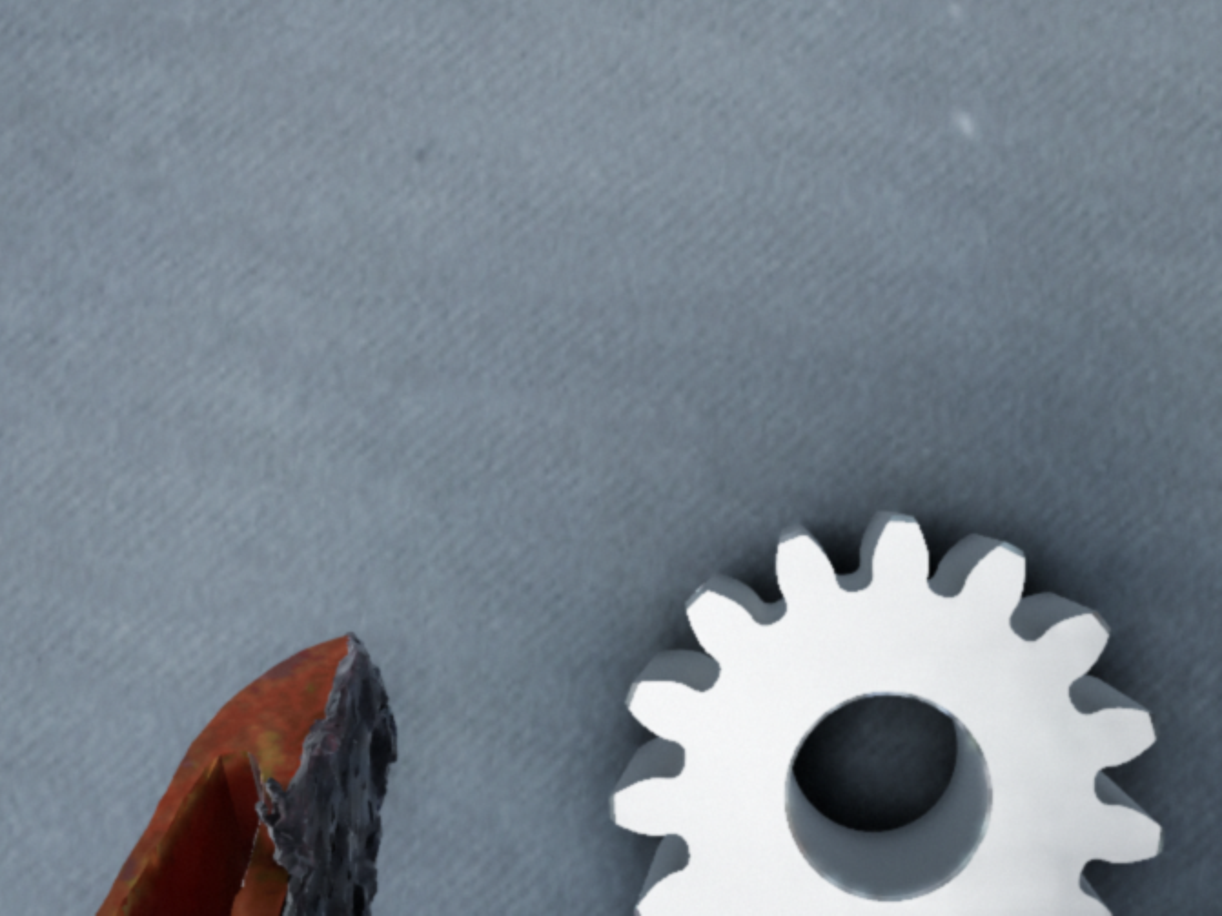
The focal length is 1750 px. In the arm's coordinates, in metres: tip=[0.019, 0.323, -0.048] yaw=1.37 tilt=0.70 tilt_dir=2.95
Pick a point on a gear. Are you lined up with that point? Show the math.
Gear: pixel (1009, 862)
Spot straight below the gripper: (915, 677)
Offset right in the image: about 0.007 m
Offset up in the image: about -0.014 m
Image right, in the arm's axes = (cos(yaw), sin(yaw)) = (cos(1.37), sin(1.37)) = (0.199, 0.980)
Image up, in the arm's axes = (-sin(yaw), cos(yaw)) = (-0.980, 0.199)
Move = offset right * image right + offset up * image up = 0.007 * (0.199, 0.980) + (-0.014) * (-0.980, 0.199) = (0.015, 0.004) m
New position = tip + move = (0.019, 0.323) + (0.015, 0.004) = (0.034, 0.327) m
Length of the move = sqrt(0.015^2 + 0.004^2) = 0.016 m
Lined up (within 0.02 m)? 0.016 < 0.02, so yes
